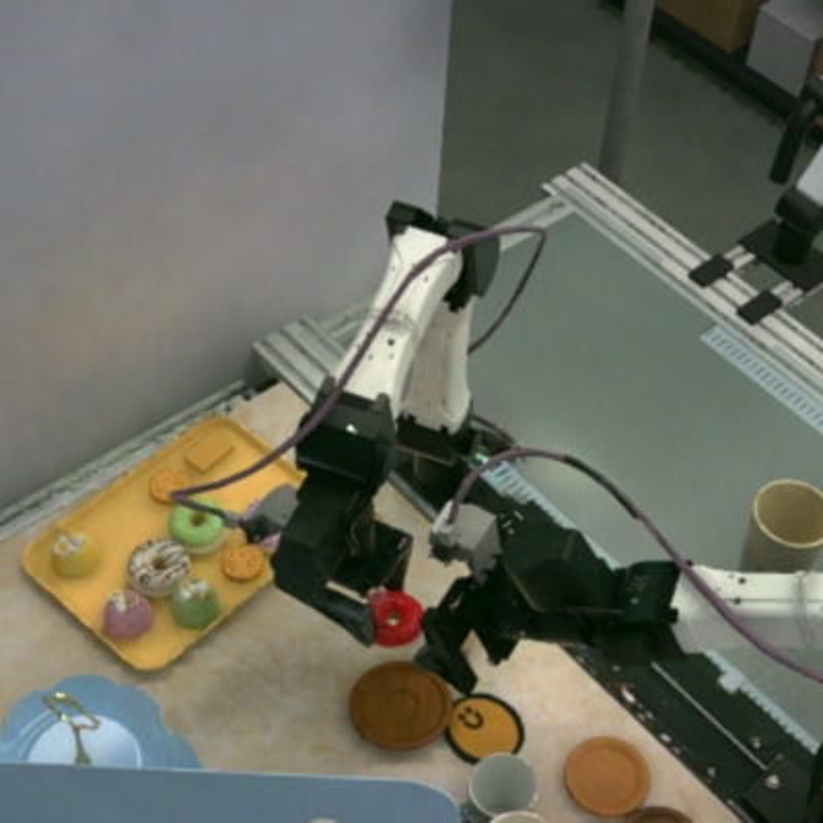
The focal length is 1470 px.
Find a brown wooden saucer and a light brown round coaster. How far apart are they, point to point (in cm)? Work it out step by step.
Brown wooden saucer: at (416, 721), depth ≈ 154.1 cm
Light brown round coaster: at (599, 786), depth ≈ 151.6 cm
Difference across the image ≈ 20.1 cm
Depth difference = 154.1 - 151.6 = 2.5 cm
Straight-line distance = √(difference across the image² + depth difference²) = √(20.1² + 2.5²) = 20.3 cm
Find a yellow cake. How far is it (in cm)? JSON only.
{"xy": [73, 560], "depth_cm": 160.5}
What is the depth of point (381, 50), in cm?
170.4
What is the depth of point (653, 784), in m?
1.53
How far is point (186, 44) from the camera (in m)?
1.49
